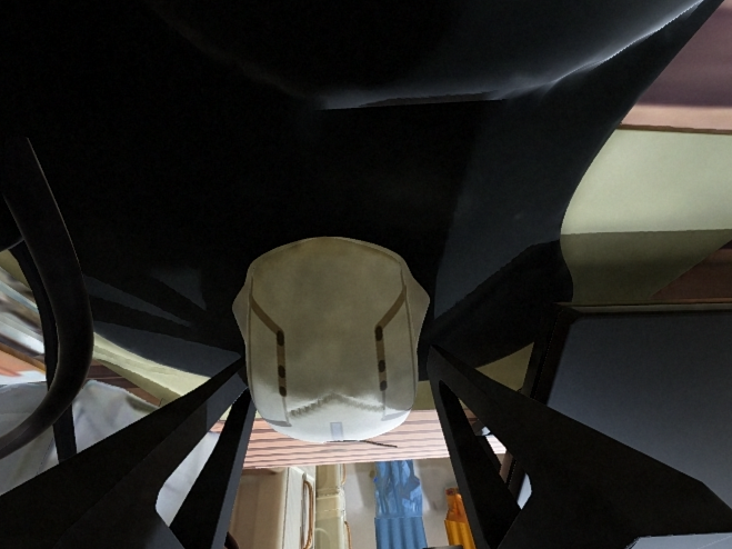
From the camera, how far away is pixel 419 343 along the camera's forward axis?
0.12 meters

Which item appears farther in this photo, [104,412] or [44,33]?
[104,412]

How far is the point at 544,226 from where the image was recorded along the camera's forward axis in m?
0.07

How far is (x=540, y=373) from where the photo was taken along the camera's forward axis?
3.54 inches

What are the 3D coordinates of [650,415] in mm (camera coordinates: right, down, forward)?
(94, 48, 91)

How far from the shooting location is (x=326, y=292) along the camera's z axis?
63mm

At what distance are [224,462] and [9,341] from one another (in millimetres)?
78

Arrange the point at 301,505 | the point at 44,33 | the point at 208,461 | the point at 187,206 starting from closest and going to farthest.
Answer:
the point at 44,33 < the point at 187,206 < the point at 208,461 < the point at 301,505

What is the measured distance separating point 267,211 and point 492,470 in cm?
10.5

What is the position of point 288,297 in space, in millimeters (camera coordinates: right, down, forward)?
(-20, 6, 63)

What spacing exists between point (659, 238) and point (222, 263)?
131mm

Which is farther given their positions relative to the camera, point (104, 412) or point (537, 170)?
point (104, 412)

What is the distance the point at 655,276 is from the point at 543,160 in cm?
8.0

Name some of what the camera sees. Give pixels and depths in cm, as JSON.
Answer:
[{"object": "pale green mat", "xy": [641, 176], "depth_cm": 7.0}, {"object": "black curved gadget", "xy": [32, 186], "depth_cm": 2.7}, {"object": "white computer mouse", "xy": [294, 317], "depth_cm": 6.3}]

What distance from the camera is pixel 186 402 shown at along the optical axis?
0.211 ft

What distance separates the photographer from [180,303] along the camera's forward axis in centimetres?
8.3

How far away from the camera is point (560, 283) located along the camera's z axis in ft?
0.31

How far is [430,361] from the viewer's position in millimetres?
112
